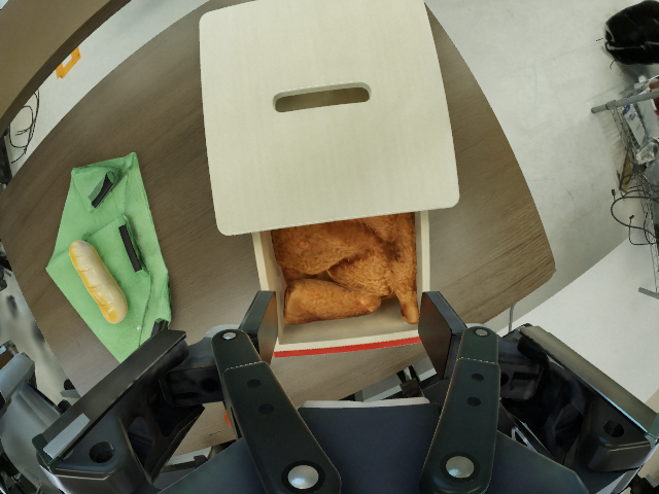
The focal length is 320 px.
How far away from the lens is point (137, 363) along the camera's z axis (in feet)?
0.233

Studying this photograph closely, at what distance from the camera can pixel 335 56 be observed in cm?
17.0

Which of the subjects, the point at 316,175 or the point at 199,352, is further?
the point at 316,175

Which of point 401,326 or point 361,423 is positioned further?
point 401,326

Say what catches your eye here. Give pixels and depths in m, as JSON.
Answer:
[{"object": "yellow toy bread", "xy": [113, 305], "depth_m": 0.277}, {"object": "wooden drawer box", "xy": [323, 125], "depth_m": 0.177}]

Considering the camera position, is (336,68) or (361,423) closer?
(361,423)

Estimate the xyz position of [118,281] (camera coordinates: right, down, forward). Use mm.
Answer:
(-225, 37, 295)

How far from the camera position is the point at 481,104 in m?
0.277

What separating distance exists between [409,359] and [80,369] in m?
0.423

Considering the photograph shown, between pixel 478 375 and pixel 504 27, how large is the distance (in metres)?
1.326

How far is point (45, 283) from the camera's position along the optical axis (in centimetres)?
30.9

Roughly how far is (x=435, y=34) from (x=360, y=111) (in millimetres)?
186

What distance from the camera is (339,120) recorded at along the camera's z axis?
6.94 inches

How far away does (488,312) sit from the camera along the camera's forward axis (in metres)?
0.309

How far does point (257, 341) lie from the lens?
0.325 ft

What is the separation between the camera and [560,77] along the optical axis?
91.2 cm

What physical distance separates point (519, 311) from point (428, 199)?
1.130m

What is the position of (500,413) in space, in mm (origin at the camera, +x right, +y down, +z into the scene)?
(209, 203, 321)
